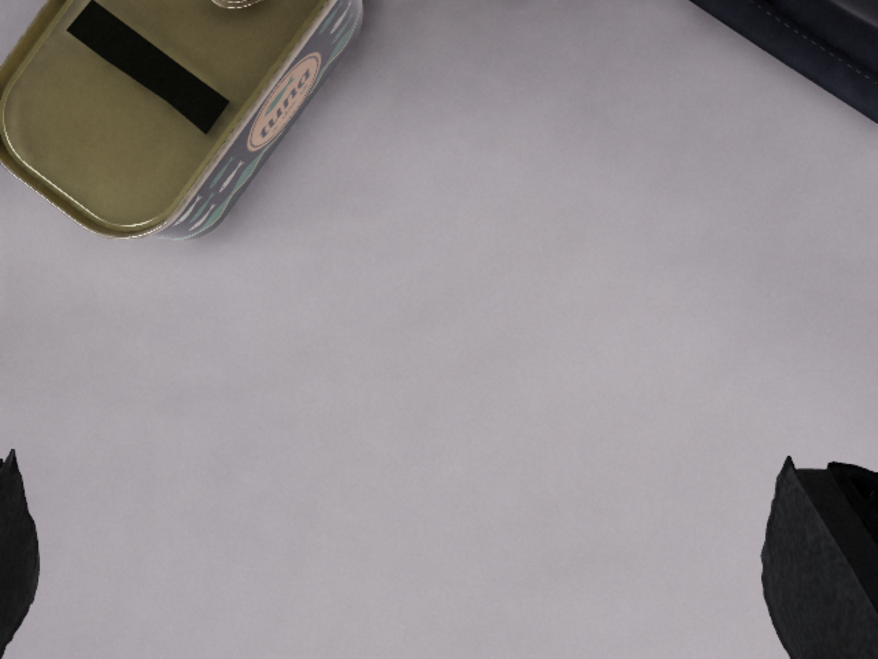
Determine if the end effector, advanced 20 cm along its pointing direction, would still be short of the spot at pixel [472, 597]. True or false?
False

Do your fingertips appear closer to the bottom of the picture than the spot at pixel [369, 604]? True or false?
False.

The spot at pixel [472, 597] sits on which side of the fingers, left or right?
From what I can see, right.

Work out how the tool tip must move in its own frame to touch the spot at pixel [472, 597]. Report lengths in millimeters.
Measured from the fingertips in the gripper frame, the spot at pixel [472, 597] lies 15 mm right, 120 mm down and 108 mm forward.

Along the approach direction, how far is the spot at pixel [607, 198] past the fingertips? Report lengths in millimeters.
The spot at pixel [607, 198] is 157 mm ahead.

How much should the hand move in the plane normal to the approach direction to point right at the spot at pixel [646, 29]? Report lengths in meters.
To line the gripper up with the spot at pixel [646, 29] in its own frame, it should move 0.066 m right and 0.036 m up.

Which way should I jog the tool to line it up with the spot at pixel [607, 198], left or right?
Right, I think.

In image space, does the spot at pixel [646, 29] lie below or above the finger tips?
The spot at pixel [646, 29] appears above the finger tips in the image.

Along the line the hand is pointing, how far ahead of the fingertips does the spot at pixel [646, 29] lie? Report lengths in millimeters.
The spot at pixel [646, 29]: 178 mm.

